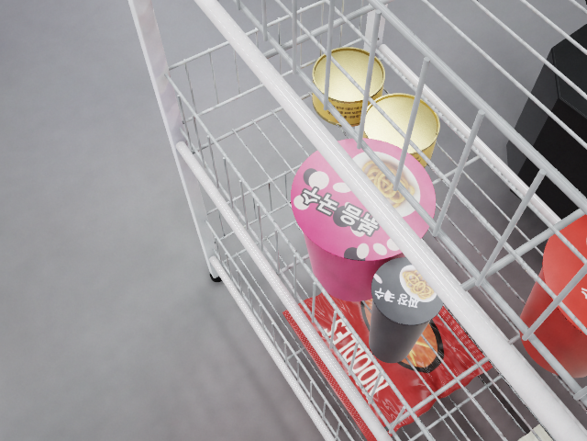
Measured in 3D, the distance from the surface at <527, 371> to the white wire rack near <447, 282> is 5 centimetres.
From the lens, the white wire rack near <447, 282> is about 27 centimetres away.
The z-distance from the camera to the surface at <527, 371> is 25 centimetres.
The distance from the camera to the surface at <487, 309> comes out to 89 centimetres.
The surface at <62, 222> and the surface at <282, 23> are 56 centimetres apart.
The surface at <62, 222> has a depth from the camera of 97 centimetres.
